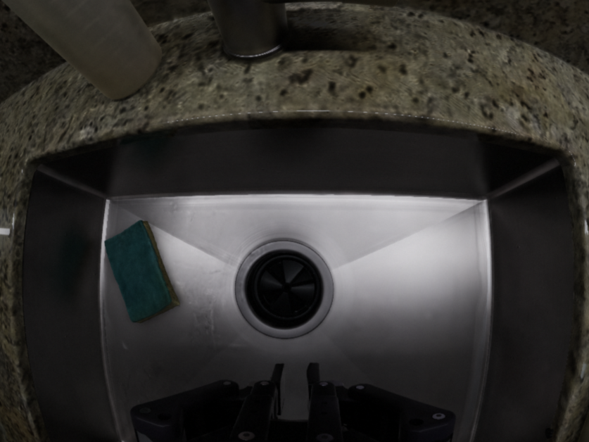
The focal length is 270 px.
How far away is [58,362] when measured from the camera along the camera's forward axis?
0.682ft

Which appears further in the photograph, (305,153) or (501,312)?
(501,312)

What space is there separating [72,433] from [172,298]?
246mm

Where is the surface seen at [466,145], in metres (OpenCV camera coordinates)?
(0.134, -0.061, 0.180)

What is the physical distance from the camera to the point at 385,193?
300 millimetres

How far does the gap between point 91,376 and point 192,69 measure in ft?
1.267

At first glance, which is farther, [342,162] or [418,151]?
[342,162]

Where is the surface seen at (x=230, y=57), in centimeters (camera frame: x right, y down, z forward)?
(-4.8, -12.0, 17.3)

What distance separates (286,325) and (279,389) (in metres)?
0.177

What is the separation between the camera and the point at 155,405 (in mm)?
86

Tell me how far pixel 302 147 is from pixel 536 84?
22.4cm

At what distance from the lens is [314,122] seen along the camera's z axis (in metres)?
0.167

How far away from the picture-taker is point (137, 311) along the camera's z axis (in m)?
0.285

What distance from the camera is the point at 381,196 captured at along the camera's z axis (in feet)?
0.988

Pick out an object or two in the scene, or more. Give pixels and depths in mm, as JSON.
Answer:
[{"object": "green sponge", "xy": [137, 272], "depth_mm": 294}]

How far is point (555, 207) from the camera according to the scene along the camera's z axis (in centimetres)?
17.0

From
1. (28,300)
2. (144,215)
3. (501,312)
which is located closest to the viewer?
(28,300)

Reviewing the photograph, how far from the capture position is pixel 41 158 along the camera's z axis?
0.186 meters
